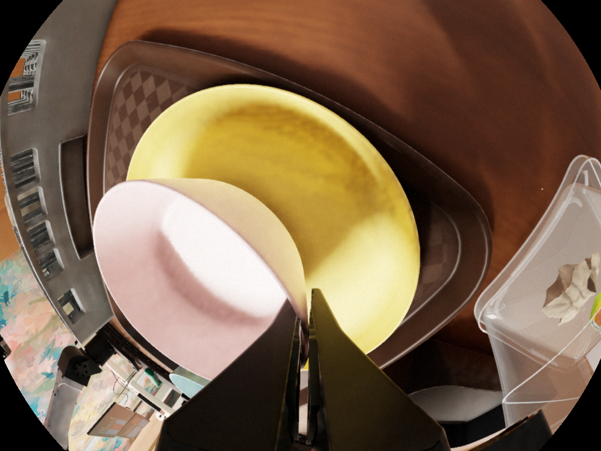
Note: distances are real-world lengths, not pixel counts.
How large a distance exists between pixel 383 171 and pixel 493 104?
0.074 metres

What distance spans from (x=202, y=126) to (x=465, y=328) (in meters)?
0.220

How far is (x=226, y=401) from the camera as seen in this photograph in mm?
30

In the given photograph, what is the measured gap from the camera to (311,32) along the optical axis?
8.0 cm

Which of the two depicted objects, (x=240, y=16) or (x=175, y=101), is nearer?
(x=240, y=16)

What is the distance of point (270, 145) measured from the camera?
103 millimetres

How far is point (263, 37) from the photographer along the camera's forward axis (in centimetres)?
8.6

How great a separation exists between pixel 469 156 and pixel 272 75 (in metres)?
0.098

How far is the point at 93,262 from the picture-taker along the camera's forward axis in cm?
21.1

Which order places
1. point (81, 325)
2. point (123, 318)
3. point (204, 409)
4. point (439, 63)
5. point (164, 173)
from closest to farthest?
point (204, 409)
point (439, 63)
point (164, 173)
point (81, 325)
point (123, 318)

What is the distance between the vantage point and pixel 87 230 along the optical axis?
201mm

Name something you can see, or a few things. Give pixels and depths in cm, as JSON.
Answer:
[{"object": "clear plastic container", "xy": [507, 274], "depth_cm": 9.0}]

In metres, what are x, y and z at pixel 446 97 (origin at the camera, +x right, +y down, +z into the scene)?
(0.068, -0.059, 0.078)

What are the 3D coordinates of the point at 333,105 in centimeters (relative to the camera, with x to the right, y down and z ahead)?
(1.2, -4.6, 7.8)

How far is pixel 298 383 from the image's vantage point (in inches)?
2.72

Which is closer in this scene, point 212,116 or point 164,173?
point 212,116

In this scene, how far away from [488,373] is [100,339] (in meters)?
0.649

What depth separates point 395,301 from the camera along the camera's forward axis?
108 millimetres
